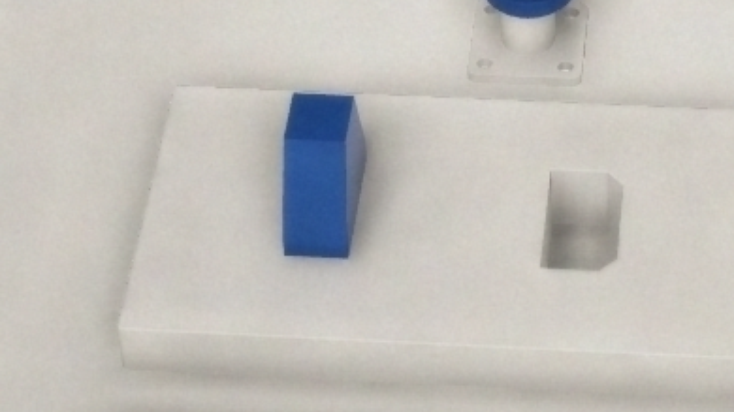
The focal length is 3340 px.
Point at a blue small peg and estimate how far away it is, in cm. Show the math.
Pixel: (341, 157)
Endpoints: (320, 257), (327, 94)
Apparent size = sqrt((327 - 320)^2 + (257 - 94)^2) = 163 px
Real size ≈ 2.3 cm
Distance from the camera = focal length * real size / apparent size = 3340 * 2.3 / 163 = 47.1 cm
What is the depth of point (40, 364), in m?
0.47
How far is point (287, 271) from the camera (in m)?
0.47
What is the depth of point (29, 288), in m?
0.48
